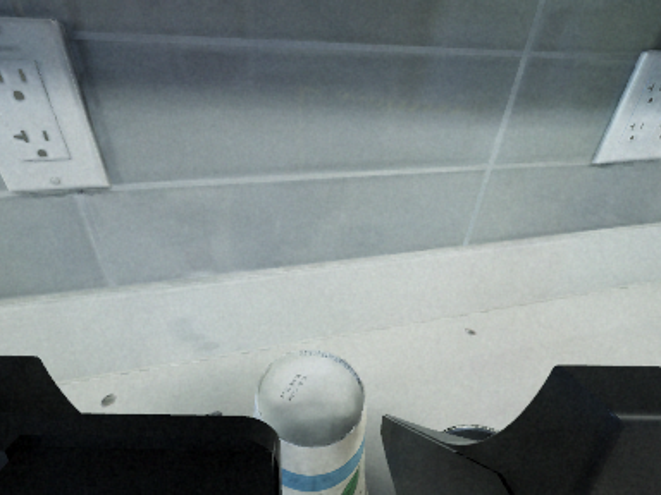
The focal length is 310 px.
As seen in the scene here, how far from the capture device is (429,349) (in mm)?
395

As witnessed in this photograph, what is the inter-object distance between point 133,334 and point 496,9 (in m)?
0.460

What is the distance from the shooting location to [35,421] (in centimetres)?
3.5

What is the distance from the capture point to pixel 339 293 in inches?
14.71

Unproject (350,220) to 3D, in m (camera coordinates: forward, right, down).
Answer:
(0.340, 0.019, -0.029)

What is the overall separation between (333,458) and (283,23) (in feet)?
0.941

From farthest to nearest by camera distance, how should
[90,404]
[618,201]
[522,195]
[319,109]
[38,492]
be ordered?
[618,201] → [522,195] → [90,404] → [319,109] → [38,492]

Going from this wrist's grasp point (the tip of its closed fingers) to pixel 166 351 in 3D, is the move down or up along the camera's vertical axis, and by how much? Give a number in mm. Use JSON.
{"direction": "down", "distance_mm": 36}

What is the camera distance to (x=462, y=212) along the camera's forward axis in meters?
0.381

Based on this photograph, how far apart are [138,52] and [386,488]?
387mm

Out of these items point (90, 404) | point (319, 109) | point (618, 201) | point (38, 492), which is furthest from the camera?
point (618, 201)

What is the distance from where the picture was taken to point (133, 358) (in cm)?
33.1

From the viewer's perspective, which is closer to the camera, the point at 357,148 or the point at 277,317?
the point at 357,148

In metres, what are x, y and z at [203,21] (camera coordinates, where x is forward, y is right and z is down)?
(0.219, -0.092, -0.163)

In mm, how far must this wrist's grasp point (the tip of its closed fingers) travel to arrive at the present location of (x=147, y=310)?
239

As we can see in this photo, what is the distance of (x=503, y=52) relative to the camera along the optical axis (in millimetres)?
301

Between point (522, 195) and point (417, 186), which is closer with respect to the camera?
point (417, 186)

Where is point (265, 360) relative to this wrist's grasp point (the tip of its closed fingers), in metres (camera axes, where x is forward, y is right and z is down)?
(0.216, -0.064, 0.051)

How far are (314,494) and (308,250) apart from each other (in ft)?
0.724

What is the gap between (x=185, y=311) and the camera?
0.322 metres

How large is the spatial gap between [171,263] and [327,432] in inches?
8.93

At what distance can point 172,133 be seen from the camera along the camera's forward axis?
0.809 ft

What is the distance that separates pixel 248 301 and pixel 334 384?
18.5cm

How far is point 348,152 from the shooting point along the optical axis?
301mm

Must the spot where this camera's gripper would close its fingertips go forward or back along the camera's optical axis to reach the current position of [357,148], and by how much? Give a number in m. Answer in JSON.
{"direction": "forward", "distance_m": 0.157}

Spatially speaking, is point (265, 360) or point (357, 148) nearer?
point (357, 148)

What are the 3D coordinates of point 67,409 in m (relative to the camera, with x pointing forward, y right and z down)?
(0.053, -0.047, 0.029)
